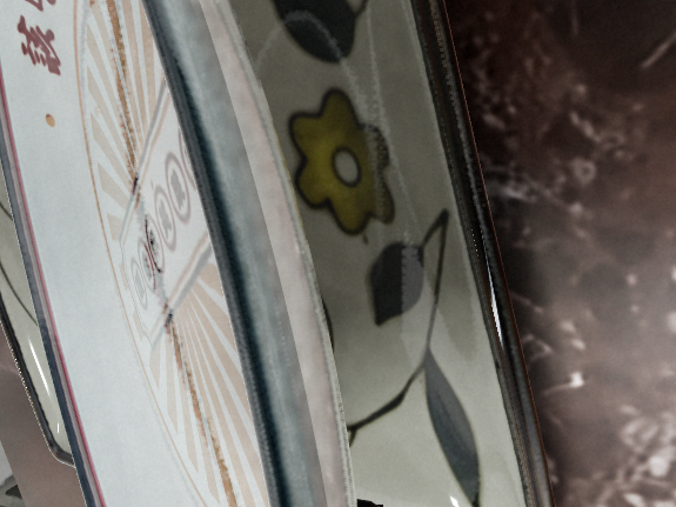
1. how about point (x=154, y=93), is it farther than 10 in from the camera
A: Yes
B: No
B
2. how far between point (x=640, y=322) and point (x=520, y=299)
No need to be exact.
1 in
3. Point (x=543, y=80) — depth?
A: 3 in
B: 6 in
B
4. From the camera's point of view, is point (x=670, y=229) or point (x=352, y=322) farther away?
A: point (x=352, y=322)
B: point (x=670, y=229)
A
5. Estimate how far from the lens point (x=33, y=213) is.
A: 9 in
B: 6 in
C: 14 in
A
